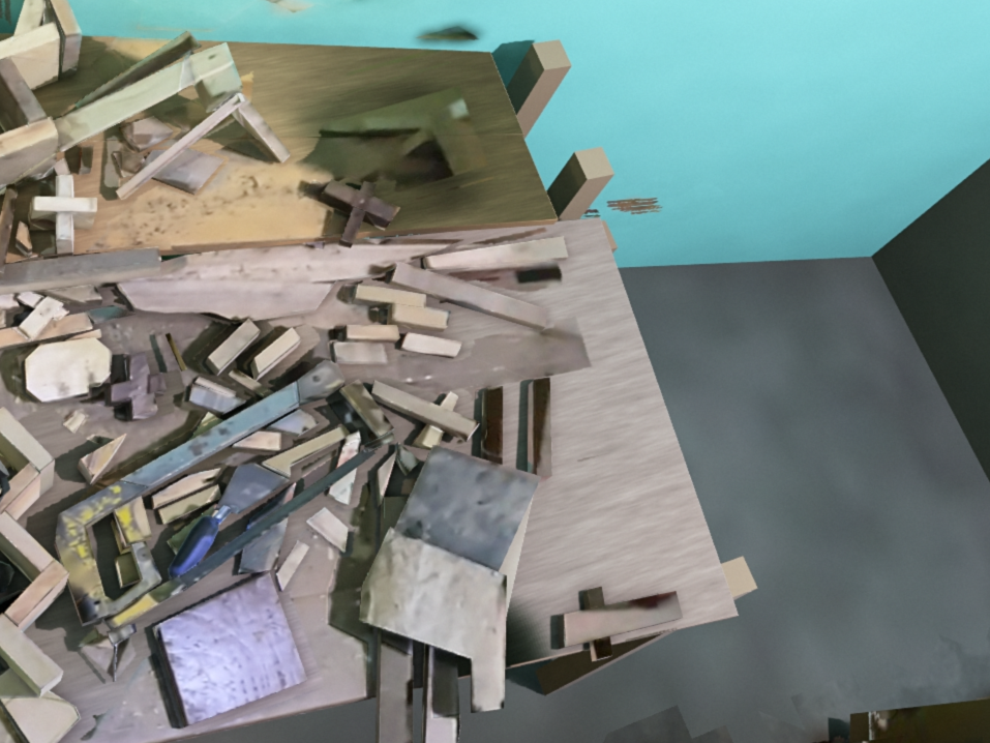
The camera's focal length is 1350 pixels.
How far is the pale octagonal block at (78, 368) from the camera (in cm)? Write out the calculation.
Physical size ≈ 9.6 cm
Edges: (24, 376), (111, 364)
Apparent size = sqrt((111 - 24)^2 + (376 - 364)^2) = 88 px
Distance = focal length * physical size / apparent size = 1350 * 9.6 / 88 = 147.3 cm
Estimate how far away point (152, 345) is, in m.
1.589
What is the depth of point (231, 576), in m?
1.523
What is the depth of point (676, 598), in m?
1.674
